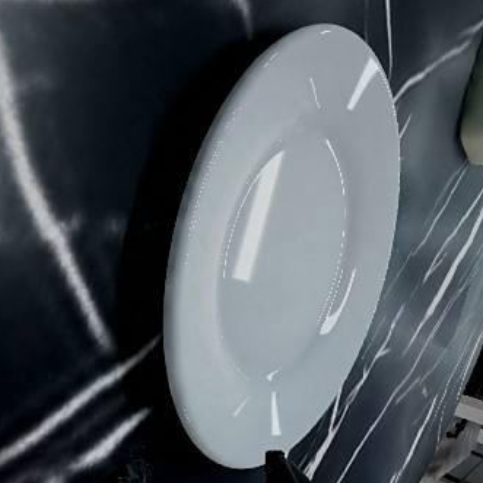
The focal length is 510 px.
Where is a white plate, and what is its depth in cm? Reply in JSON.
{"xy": [294, 222], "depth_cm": 18.8}
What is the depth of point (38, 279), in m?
0.113
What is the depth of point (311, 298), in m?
0.215
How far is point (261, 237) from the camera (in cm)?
17.3
